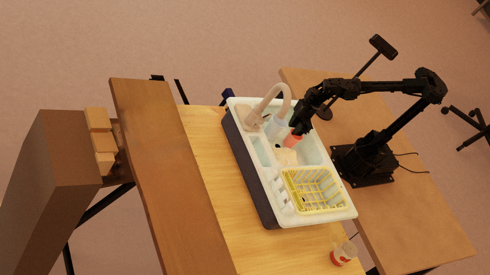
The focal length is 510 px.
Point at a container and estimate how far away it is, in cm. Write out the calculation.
Location: (340, 255)
Edges: (332, 262), (355, 245)
Span in the image = √((355 − 332)² + (262 − 245)²) = 29 px
Physical span ≈ 7.3 cm
Depth = focal length × physical span ÷ span in the image = 510 × 7.3 ÷ 29 = 128.4 cm
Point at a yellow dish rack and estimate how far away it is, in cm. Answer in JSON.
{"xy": [293, 197], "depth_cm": 124.0}
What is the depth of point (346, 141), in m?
1.70
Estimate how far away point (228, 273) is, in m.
1.03
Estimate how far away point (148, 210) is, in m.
1.03
